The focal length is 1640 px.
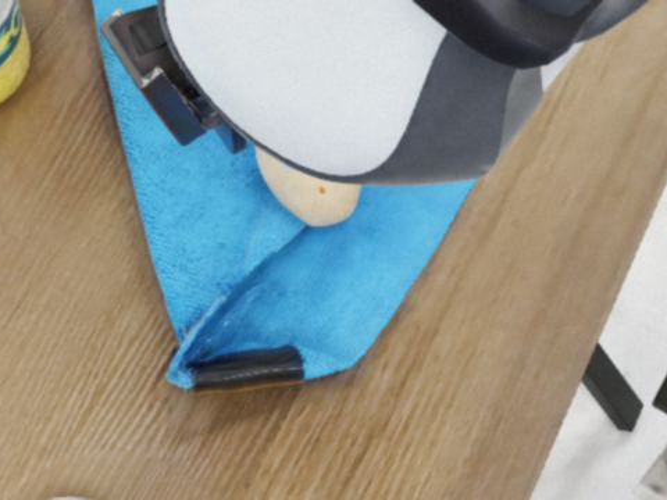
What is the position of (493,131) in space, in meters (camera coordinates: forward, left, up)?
(0.348, -0.034, 0.025)

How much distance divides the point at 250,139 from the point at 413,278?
0.343 m

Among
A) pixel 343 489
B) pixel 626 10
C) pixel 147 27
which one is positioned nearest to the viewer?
pixel 626 10

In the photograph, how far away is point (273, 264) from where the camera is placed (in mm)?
718

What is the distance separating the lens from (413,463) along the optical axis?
0.692 metres

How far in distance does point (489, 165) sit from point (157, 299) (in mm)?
373

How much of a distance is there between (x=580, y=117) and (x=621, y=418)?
2.287ft

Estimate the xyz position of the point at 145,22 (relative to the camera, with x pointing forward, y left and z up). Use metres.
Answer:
(0.571, 0.066, 0.079)

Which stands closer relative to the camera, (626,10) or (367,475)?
(626,10)

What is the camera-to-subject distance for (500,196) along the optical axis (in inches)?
29.36

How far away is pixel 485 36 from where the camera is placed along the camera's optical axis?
30.4 centimetres

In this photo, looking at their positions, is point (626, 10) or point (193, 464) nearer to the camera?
point (626, 10)

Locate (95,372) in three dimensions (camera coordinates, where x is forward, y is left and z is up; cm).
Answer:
(70.5, 10.3, -5.3)

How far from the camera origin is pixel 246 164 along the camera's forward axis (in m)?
0.741

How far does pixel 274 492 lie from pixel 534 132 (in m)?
0.209

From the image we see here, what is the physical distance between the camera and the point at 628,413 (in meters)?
1.423

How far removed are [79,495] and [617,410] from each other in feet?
2.647

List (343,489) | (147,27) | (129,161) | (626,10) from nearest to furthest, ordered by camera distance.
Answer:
(626,10) < (147,27) < (343,489) < (129,161)

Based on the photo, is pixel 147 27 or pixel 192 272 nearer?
pixel 147 27

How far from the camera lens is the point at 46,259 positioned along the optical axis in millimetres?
727

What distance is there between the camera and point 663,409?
725 mm

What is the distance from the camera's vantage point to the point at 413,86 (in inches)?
13.23

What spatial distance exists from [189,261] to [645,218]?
20.6 centimetres
